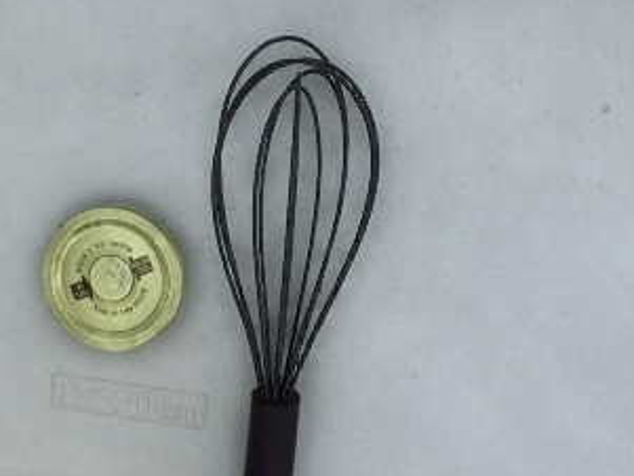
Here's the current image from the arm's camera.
- What's the distance from my viewpoint to pixel (102, 43)?
A) 0.076 metres
B) 0.145 metres
C) 0.278 metres
- C
- Give me the depth of the gold jar lid at (127, 274).
A) 0.277 metres
B) 0.488 metres
- A
- Guess how far pixel (310, 255) is from the lens.
A) 0.581 metres
B) 0.129 metres
C) 0.274 metres
D) 1.235 metres
- C
- In this picture, how far from the camera is pixel (420, 119)?
A) 0.268 metres
B) 1.975 metres
C) 0.521 metres
D) 1.015 metres
- A
